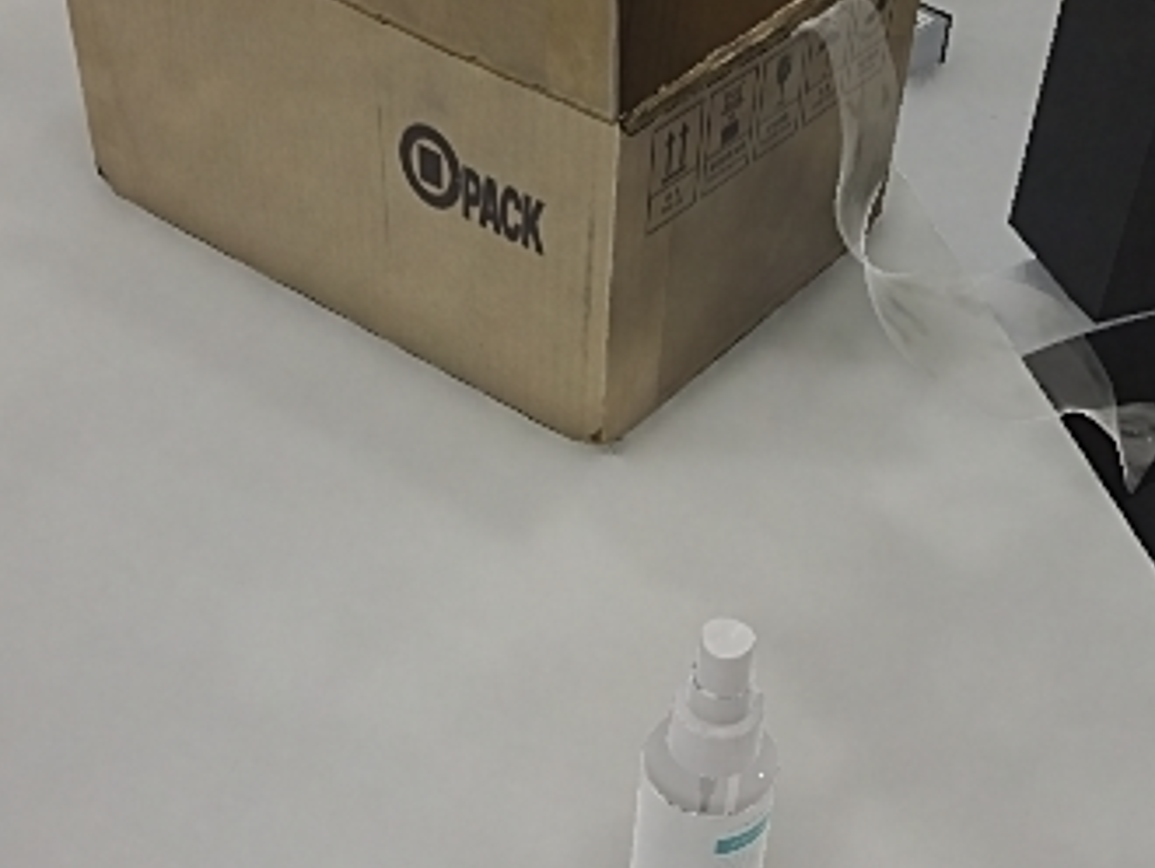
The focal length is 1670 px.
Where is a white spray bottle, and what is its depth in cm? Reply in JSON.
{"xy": [673, 838], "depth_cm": 47.5}
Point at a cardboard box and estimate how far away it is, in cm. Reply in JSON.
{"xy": [309, 19], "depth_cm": 65.9}
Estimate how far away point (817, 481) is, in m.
0.704
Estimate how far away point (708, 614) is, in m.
0.639
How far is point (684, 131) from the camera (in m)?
0.639
